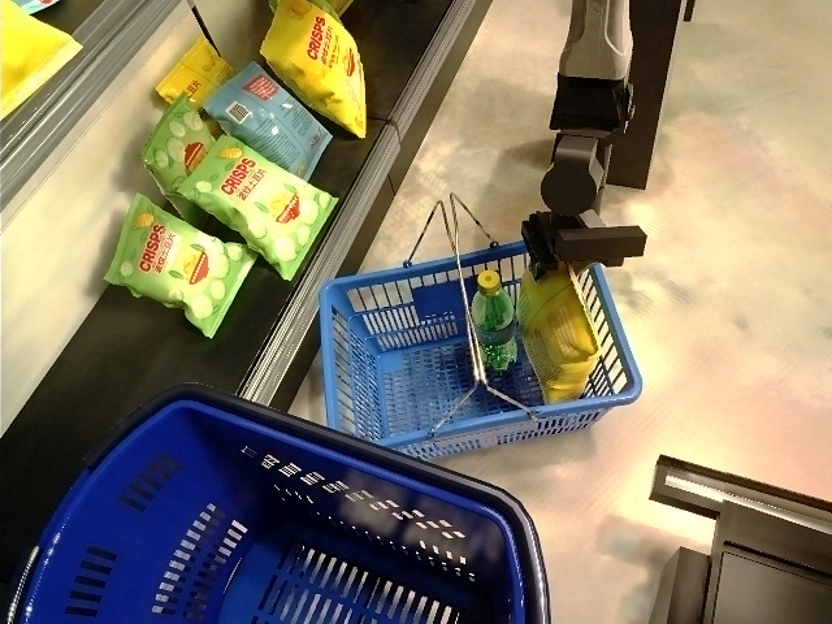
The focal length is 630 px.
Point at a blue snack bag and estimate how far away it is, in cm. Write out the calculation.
Pixel: (280, 115)
Edges: (225, 83), (314, 166)
Span in the image = √((314 - 225)² + (166 - 83)²) = 122 px
Physical span ≈ 18.5 cm
Depth = focal length × physical span / span in the image = 630 × 18.5 / 122 = 95.5 cm
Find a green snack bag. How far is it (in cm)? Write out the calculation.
Pixel: (277, 217)
Edges: (194, 170), (313, 240)
Span in the image = √((313 - 194)² + (240 - 170)²) = 138 px
Physical span ≈ 19.9 cm
Depth = focal length × physical span / span in the image = 630 × 19.9 / 138 = 90.8 cm
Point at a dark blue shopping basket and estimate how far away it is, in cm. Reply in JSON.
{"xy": [502, 536], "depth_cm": 52.0}
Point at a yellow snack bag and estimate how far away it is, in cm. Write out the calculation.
Pixel: (298, 48)
Edges: (274, 15), (365, 106)
Span in the image = √((365 - 274)² + (106 - 15)²) = 129 px
Physical span ≈ 20.6 cm
Depth = focal length × physical span / span in the image = 630 × 20.6 / 129 = 100.6 cm
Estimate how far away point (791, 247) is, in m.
1.061
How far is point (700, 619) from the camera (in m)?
0.649
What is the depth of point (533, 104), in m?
1.345
